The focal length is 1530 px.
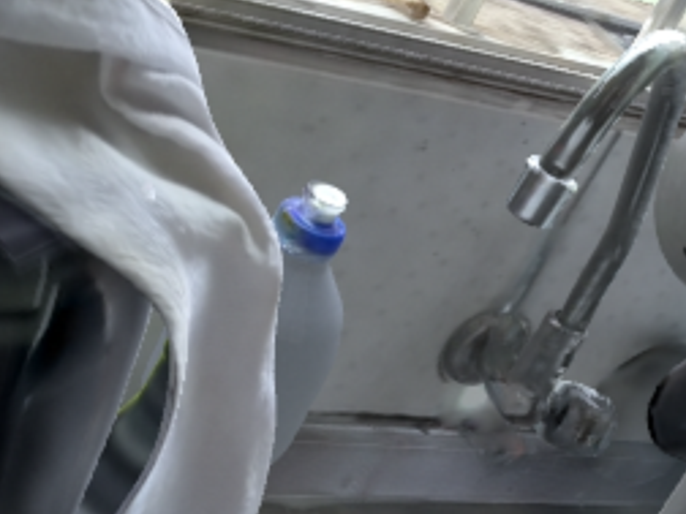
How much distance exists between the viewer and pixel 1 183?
0.357 metres

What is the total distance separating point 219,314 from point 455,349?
393 mm

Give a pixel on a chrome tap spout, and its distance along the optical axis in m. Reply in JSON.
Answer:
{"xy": [545, 191], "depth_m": 0.590}

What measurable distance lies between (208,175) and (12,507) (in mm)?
109

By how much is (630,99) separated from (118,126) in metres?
0.248

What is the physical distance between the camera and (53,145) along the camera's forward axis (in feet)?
1.221

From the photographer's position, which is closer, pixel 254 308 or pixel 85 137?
pixel 85 137

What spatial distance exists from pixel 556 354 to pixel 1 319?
1.520 feet

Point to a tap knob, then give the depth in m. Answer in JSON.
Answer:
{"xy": [573, 417], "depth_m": 0.782}

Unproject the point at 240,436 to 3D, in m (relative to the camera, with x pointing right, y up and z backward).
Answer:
(-0.030, -0.053, -0.448)

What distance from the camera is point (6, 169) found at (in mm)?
360

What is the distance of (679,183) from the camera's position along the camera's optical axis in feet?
1.338

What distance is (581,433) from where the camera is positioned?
0.787m

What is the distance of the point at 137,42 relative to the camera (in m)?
0.404

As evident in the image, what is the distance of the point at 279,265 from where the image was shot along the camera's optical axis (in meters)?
0.434

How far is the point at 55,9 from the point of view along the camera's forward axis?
381 millimetres

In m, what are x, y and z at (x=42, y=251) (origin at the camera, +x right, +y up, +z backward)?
(-0.070, 0.001, -0.352)
